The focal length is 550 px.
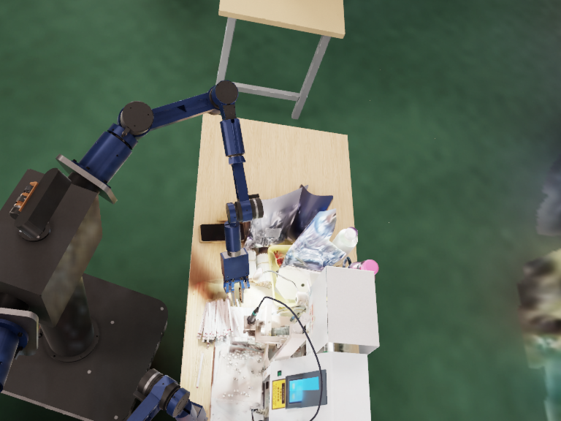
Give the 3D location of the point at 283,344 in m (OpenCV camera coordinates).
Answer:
(0.009, 0.369, 1.523)

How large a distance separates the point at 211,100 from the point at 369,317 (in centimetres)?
79.0

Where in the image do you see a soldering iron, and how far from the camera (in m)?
[248,325], 1.590 m

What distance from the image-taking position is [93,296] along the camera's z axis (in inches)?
83.54

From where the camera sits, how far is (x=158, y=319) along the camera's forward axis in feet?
7.002

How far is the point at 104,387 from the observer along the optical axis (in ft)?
6.470

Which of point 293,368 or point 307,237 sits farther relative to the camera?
point 307,237

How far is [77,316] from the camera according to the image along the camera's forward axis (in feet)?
5.564

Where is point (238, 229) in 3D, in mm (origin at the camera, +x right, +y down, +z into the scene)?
(-127, 58, 1670)

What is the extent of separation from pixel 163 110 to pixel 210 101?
14.5cm

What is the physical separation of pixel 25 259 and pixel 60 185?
212mm

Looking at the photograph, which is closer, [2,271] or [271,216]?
[2,271]

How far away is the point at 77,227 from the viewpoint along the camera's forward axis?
1.324 metres

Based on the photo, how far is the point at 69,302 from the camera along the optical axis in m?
1.566

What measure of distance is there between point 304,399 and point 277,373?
12.7 cm

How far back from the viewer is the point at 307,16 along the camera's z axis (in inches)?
103.16

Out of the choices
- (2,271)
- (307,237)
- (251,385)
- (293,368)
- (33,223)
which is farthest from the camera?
(307,237)

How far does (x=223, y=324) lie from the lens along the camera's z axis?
1.775 metres
